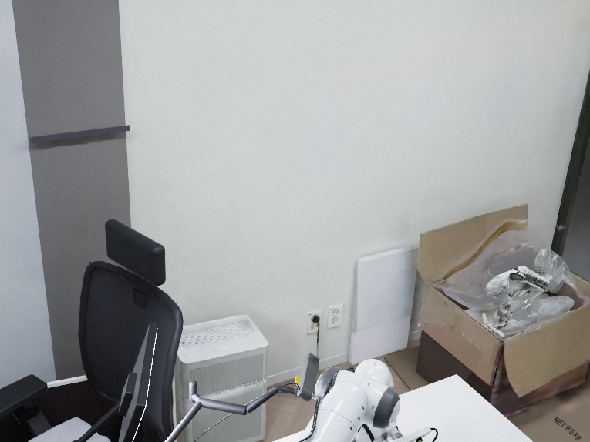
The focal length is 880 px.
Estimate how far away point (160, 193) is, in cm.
330.7
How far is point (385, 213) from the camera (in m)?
4.029
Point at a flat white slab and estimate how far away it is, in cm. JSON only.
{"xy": [376, 273], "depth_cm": 411.4}
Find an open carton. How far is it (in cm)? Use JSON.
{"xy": [493, 304], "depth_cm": 424.3}
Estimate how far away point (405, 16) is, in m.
3.570
